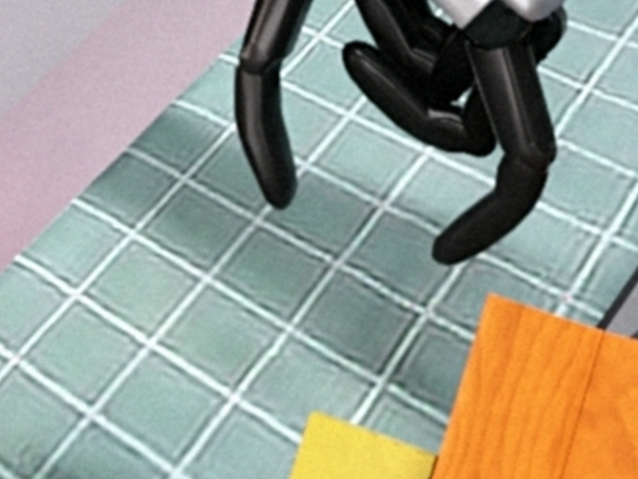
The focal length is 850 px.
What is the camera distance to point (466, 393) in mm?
190

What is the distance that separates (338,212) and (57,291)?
0.14 metres

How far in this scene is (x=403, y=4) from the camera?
1.003ft

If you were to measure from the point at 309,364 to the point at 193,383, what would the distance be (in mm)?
50

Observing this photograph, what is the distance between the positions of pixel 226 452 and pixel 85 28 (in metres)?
1.36

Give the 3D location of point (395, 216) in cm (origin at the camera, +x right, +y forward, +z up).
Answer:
(3.6, 40.2, 1.1)

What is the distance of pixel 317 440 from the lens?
204mm

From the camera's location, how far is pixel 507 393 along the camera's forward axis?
0.19 m

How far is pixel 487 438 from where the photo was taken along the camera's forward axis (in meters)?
0.19

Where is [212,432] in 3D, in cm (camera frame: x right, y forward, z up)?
(-4.4, 35.1, -8.0)

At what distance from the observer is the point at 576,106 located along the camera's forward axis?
42.8cm

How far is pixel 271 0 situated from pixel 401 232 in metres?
0.16

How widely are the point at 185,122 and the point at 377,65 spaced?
19.0 cm

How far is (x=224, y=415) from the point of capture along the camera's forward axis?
0.35m

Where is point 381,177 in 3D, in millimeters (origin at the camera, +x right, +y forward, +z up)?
(31, 415, 30)

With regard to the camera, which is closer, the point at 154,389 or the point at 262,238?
the point at 154,389

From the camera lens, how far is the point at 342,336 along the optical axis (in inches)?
14.57

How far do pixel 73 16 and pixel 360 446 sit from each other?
152.2 centimetres

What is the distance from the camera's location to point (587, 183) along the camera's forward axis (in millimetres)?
402
